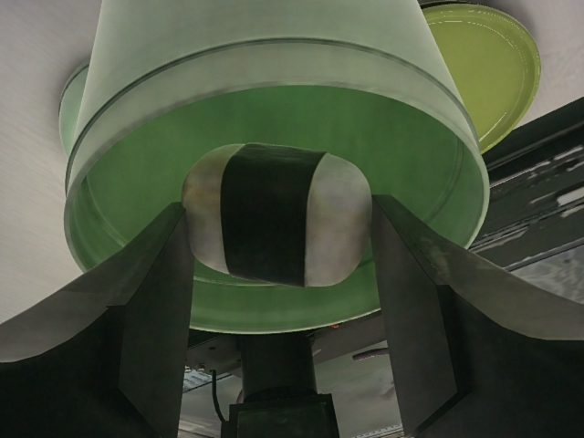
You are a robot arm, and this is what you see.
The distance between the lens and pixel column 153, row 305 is 4.0 in.
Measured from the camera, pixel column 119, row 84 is 4.4 in away.
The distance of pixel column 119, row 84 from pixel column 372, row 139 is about 4.4 in.
